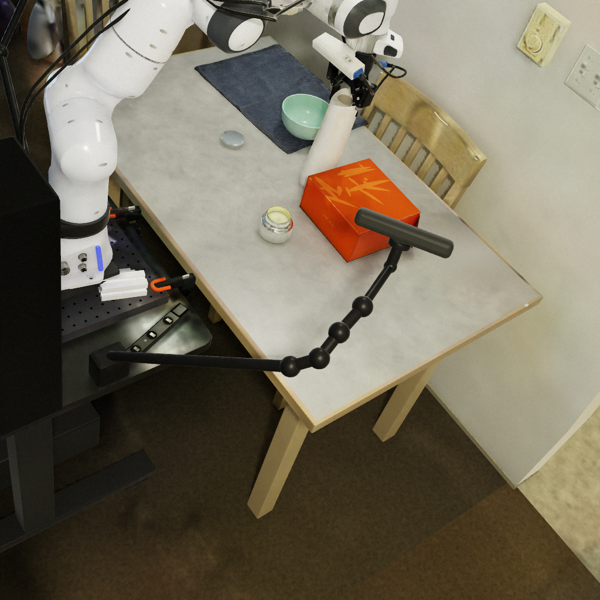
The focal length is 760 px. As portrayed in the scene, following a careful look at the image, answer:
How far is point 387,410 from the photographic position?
2.340m

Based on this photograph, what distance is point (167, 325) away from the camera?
159.1cm

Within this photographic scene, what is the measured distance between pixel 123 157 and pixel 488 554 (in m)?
1.543

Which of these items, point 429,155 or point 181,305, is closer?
point 181,305

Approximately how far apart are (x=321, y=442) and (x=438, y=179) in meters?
0.885

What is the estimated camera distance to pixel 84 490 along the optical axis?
2.003 m

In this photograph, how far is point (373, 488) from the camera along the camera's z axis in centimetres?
230.7

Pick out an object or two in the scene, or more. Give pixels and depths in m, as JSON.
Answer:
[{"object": "wooden chair", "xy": [412, 116], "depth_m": 2.145}, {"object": "silver container", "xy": [276, 219], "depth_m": 1.802}]

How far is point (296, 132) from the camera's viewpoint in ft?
6.704

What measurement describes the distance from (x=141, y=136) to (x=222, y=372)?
843 millimetres

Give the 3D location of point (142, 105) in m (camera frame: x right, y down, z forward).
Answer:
(-0.425, -0.522, 2.035)

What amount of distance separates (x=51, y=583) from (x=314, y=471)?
2.617ft

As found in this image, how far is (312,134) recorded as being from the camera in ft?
6.691

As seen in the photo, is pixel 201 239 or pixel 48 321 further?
pixel 201 239

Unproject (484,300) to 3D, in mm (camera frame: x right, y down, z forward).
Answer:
(452, 1, 1849)

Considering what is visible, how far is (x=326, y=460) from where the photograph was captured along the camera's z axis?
91.91 inches

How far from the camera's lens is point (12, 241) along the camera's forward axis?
1030 mm

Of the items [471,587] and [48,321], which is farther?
[471,587]
